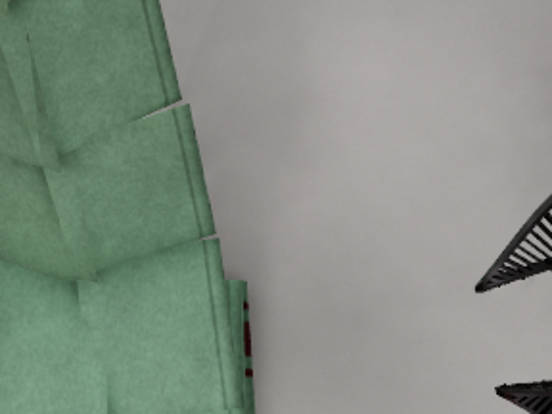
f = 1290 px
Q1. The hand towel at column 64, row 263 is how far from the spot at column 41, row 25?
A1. The real-world distance between the spot at column 41, row 25 and the hand towel at column 64, row 263 is approximately 143 mm.

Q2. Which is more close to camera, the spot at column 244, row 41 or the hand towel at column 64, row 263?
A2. Of the hand towel at column 64, row 263 and the spot at column 244, row 41, the one nearer the lens is the hand towel at column 64, row 263.

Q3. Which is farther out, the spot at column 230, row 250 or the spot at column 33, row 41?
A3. Of the two, the spot at column 230, row 250 and the spot at column 33, row 41, the farther is the spot at column 230, row 250.

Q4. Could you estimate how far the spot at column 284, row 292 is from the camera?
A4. The spot at column 284, row 292 lies at roughly 702 mm from the camera.

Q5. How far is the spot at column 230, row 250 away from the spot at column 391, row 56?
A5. Measured point to point, the spot at column 230, row 250 and the spot at column 391, row 56 are 171 mm apart.

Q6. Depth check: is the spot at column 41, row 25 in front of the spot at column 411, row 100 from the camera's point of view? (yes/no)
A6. Yes

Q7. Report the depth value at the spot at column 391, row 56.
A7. Seen from the camera, the spot at column 391, row 56 lies at a depth of 793 mm.

